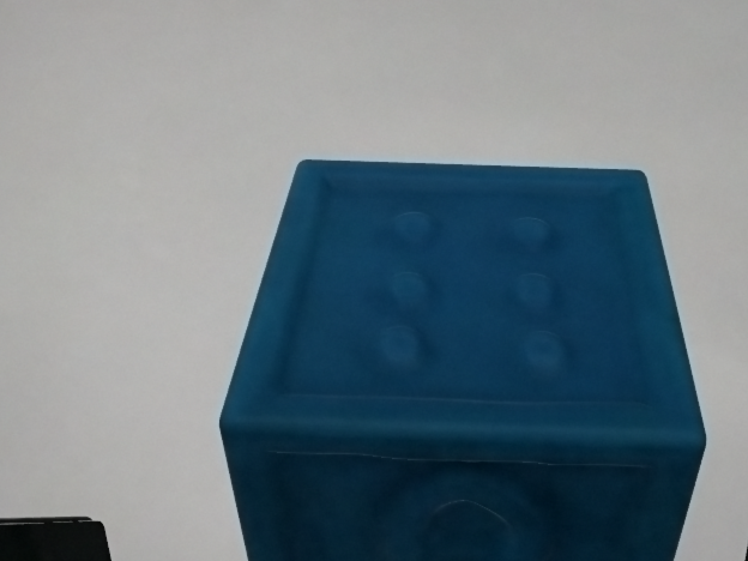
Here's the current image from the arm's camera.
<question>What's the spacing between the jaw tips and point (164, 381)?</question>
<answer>12.3 inches</answer>
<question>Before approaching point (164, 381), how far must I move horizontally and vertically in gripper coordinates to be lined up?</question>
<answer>left: 4.7 inches / down: 5.8 inches</answer>
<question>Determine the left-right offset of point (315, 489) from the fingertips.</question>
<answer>left: 0.5 inches</answer>
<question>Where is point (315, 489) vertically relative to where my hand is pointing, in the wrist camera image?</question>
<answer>up: 0.2 inches</answer>
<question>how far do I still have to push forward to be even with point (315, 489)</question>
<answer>0.2 inches</answer>
